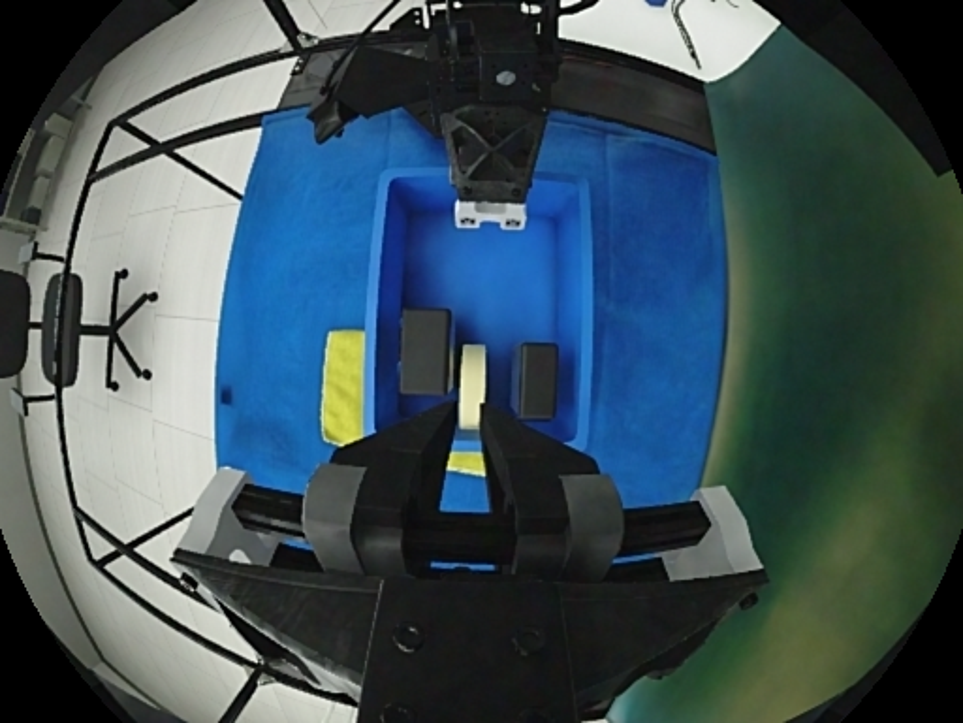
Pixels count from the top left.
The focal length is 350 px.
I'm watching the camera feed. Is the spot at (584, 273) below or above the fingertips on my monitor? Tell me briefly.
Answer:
In the picture, the spot at (584, 273) is above the fingertips.
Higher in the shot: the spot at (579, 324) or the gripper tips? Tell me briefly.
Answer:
In the shot, the spot at (579, 324) appears higher than the gripper tips.
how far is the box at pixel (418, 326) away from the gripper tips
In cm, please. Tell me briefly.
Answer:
roughly 13.0 centimeters
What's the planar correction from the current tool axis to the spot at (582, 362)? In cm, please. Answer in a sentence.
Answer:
The alignment correction needed for the spot at (582, 362) in the end effector's frame is 8.5 centimeters to the right and 3.1 centimeters down.
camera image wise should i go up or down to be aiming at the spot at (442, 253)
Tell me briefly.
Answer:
Up, in the image.
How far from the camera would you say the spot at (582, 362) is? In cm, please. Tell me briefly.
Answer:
Looks like 26.8 centimeters.
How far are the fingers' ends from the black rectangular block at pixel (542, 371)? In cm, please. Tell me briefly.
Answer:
12.0 centimeters away.
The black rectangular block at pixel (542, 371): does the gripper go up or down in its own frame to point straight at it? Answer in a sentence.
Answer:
In the tool frame, pointing straight at the black rectangular block at pixel (542, 371) requires the gripper to move down.
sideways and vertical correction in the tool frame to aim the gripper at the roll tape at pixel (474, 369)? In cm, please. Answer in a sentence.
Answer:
Move 0.1 centimeters to the right and 3.6 centimeters down.
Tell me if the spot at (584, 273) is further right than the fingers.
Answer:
Yes.
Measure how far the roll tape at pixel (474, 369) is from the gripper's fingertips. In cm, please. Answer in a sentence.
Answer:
I'd put it at 10.9 centimeters.
